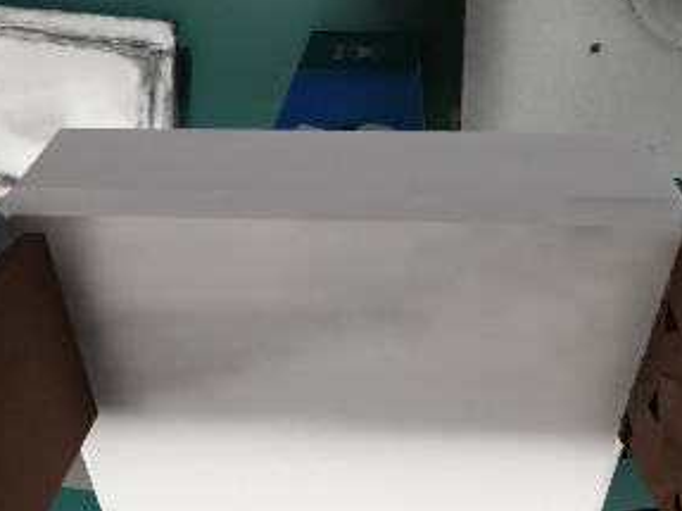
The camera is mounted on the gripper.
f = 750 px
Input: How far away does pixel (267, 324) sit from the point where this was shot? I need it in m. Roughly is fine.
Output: 0.07 metres
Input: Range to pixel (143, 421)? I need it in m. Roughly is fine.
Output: 0.08 metres
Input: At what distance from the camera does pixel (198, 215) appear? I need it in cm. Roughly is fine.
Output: 7 centimetres
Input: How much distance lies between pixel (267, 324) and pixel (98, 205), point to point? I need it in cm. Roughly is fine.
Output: 2 centimetres
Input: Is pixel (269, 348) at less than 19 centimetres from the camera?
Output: yes
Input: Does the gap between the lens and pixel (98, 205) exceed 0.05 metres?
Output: yes
